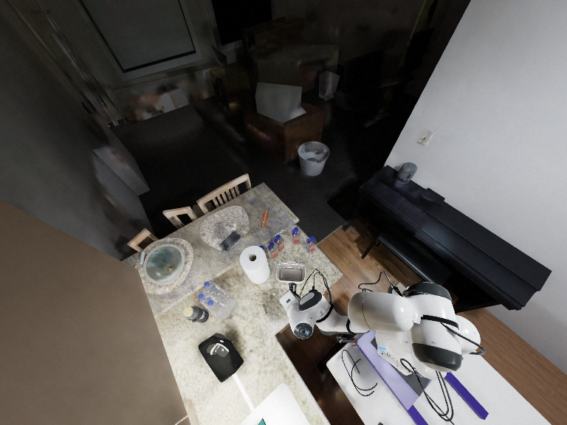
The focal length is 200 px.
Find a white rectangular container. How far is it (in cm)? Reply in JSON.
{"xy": [283, 273], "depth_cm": 133.8}
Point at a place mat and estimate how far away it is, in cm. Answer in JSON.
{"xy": [212, 235], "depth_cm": 139.3}
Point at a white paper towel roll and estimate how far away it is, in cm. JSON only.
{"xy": [254, 263], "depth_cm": 110.4}
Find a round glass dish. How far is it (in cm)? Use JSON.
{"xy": [169, 258], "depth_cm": 128.2}
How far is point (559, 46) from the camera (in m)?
0.954
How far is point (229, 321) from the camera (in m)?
1.192
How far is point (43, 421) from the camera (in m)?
0.276
